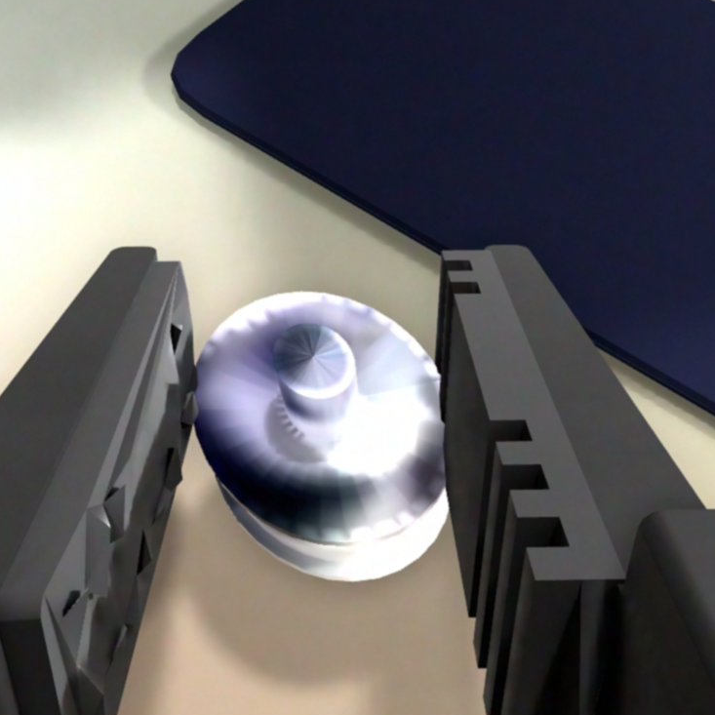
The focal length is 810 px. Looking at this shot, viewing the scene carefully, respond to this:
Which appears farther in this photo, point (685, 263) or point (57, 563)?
point (685, 263)

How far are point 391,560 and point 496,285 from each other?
26 mm

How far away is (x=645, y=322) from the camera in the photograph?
9.5 cm

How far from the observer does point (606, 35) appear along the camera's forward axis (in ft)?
0.399

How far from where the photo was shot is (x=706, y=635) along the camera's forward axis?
0.027 metres

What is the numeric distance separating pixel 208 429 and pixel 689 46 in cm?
9.8

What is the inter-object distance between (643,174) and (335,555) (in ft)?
0.227

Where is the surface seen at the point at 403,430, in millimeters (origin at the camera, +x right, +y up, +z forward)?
(4, -6, 67)

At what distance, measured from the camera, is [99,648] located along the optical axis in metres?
0.043

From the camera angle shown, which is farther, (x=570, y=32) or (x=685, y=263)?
(x=570, y=32)

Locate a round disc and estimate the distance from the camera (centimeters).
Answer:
[344,481], 6.4 centimeters

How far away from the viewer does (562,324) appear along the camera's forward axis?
2.18 inches

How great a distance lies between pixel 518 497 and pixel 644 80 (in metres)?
0.096

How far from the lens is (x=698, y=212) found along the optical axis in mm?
104

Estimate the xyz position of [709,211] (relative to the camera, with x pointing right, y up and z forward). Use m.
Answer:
(0.045, 0.019, 0.104)

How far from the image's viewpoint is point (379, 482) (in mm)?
64

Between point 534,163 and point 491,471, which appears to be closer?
point 491,471

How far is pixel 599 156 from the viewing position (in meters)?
0.109
